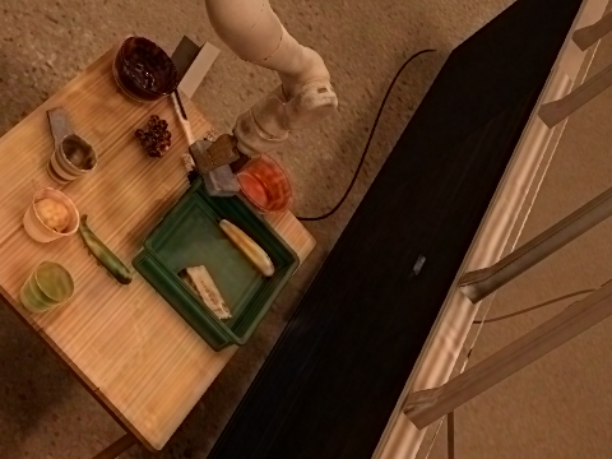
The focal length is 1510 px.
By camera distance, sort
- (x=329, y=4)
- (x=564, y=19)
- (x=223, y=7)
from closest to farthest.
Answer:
1. (x=223, y=7)
2. (x=564, y=19)
3. (x=329, y=4)

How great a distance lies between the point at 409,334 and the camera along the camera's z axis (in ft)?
9.56

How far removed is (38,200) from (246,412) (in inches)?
35.84

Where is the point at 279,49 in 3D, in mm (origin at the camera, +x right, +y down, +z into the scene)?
(-42, -289, 2416)

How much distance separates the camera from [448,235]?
129.25 inches

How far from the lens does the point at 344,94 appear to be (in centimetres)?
450.4

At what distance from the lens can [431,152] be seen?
4.08 metres

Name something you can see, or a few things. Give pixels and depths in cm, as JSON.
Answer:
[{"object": "green cup", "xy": [47, 273], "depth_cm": 257.1}, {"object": "striped container", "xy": [82, 160], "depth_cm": 277.9}, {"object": "dark purple bowl", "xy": [157, 78], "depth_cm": 309.9}, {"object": "green tray", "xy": [172, 253], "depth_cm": 288.1}, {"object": "long green vegetable", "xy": [107, 256], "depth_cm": 271.9}]

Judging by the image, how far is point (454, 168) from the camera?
373.0 cm

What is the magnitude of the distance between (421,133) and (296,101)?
5.870ft

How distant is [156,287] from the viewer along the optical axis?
2.79m

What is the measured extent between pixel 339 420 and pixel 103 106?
0.77 metres

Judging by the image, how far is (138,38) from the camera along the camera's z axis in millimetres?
3054

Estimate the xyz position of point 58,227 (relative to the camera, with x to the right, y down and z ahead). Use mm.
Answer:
(-436, -3, 2654)

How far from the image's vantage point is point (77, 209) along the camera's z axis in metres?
2.77

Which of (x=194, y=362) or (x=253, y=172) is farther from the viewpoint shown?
(x=253, y=172)

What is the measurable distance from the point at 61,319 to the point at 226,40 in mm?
595

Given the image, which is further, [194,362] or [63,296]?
[194,362]
